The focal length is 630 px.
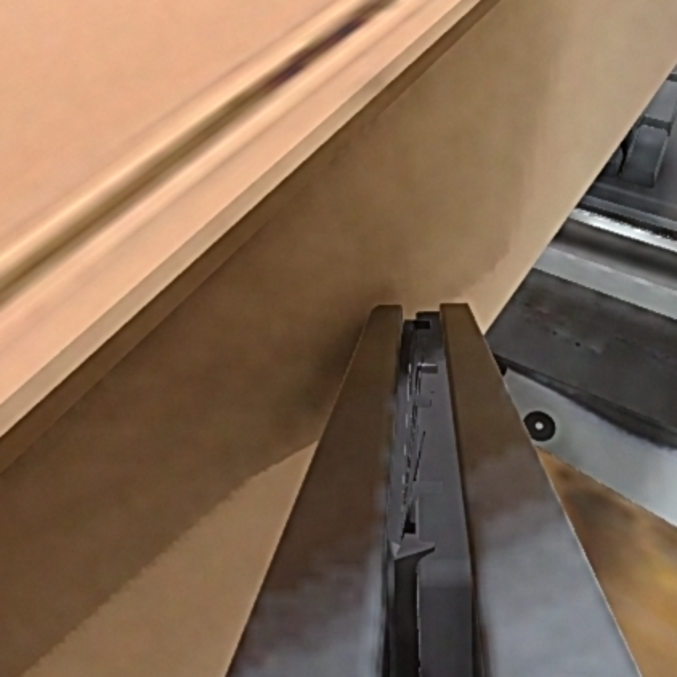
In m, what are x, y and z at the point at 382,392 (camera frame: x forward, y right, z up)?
(0.058, 0.005, -0.004)

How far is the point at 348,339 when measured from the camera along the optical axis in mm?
80

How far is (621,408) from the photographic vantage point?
39.3 centimetres

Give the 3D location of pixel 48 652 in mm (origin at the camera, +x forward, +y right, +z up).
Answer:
(62, -23, -25)

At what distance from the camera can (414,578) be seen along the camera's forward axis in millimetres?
38

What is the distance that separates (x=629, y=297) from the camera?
0.319 meters

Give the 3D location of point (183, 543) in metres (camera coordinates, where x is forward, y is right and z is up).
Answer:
(0.071, -0.015, -0.019)

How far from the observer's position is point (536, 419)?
1.299 feet

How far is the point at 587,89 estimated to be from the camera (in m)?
0.113

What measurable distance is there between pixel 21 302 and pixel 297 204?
26 mm

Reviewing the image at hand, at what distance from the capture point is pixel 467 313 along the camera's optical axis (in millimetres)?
76

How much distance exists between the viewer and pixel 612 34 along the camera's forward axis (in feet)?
0.361

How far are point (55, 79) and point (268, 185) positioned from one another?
0.023 m

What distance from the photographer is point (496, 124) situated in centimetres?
8.5
